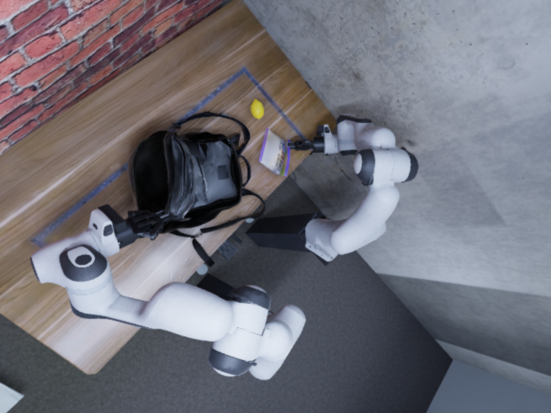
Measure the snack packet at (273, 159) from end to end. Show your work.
Real span ≈ 15.5 cm
Endpoints: (271, 171), (279, 138)
Span in the image = √((279 - 271)² + (171 - 138)²) = 34 px
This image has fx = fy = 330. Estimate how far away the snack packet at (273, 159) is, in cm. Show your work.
Distance = focal length × real span / span in the image = 330 × 15.5 / 34 = 150.4 cm
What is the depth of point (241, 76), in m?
1.499
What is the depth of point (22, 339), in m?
1.738
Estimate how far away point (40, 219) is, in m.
1.125
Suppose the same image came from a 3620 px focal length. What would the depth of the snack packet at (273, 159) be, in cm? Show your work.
Distance = focal length × real span / span in the image = 3620 × 15.5 / 34 = 1650.3 cm
